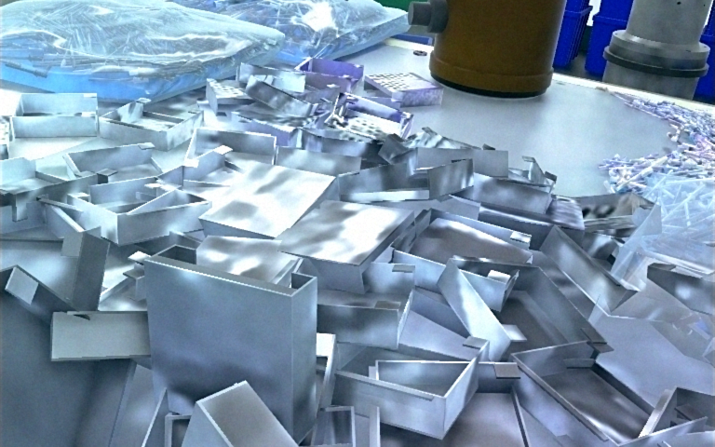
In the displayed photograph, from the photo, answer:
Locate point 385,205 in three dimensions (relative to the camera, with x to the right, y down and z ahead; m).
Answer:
(0.014, -0.009, 0.345)

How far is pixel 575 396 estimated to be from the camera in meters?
0.22

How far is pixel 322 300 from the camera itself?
24.1 centimetres

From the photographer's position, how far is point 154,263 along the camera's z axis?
0.17 metres

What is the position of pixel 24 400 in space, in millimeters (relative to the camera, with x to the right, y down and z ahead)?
(-79, 42, 166)

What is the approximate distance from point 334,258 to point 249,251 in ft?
0.11

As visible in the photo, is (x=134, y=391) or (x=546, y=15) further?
(x=546, y=15)

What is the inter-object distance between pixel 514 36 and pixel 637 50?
55.2cm

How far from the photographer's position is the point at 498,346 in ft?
0.71

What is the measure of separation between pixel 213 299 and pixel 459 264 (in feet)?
0.35

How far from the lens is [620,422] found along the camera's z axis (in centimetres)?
21.2

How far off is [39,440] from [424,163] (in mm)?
187

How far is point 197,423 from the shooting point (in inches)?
5.36

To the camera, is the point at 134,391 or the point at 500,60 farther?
the point at 500,60

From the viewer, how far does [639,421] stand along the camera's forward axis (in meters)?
0.21

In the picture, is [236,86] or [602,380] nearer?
[602,380]

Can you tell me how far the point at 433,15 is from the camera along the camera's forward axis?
525 millimetres

